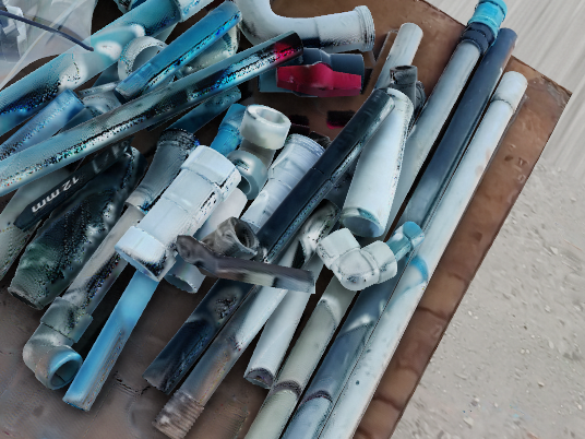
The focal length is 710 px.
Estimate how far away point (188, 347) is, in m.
0.50
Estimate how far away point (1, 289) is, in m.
0.52
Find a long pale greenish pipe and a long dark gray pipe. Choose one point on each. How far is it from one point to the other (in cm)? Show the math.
Long pale greenish pipe: at (287, 396), depth ≈ 51.2 cm
Long dark gray pipe: at (368, 311), depth ≈ 54.9 cm
Difference in the image plane ≈ 8.3 cm
Depth difference = 54.9 − 51.2 = 3.7 cm
Straight-line distance = √(difference in the image plane² + depth difference²) = √(8.3² + 3.7²) = 9.1 cm
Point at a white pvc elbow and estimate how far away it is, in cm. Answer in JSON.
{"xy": [342, 244], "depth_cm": 53.1}
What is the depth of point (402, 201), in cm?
59.2
